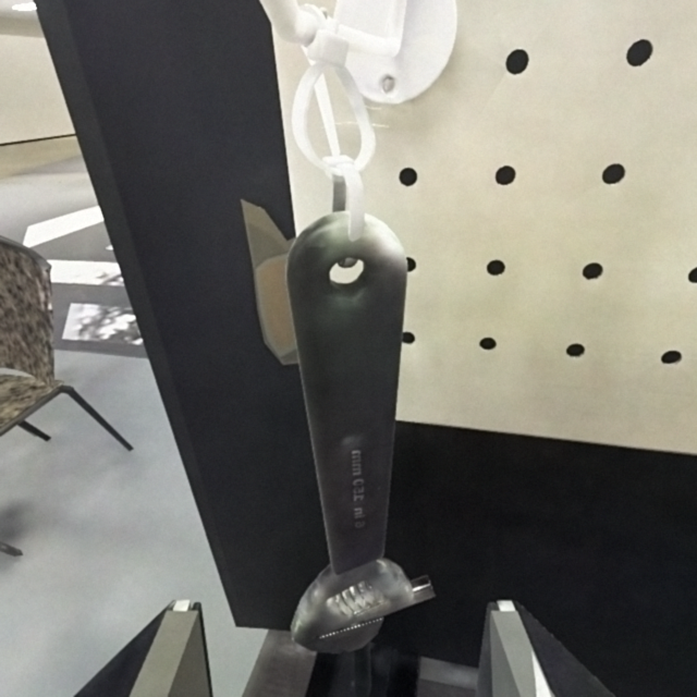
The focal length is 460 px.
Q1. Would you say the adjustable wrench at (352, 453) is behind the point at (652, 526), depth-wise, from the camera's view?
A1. No.

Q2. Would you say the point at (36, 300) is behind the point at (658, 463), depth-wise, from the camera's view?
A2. Yes.

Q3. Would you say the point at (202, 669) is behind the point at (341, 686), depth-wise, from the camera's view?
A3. No.

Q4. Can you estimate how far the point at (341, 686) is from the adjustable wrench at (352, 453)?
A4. 329 mm.

